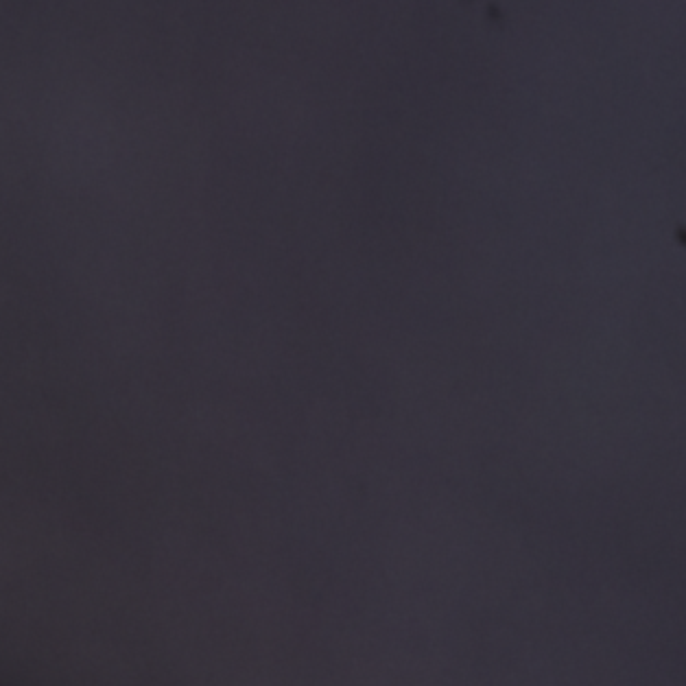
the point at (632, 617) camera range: 14.5 in.
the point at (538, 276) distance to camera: 14.0 in.
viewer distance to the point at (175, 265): 17.4 in.
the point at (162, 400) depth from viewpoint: 18.4 in.
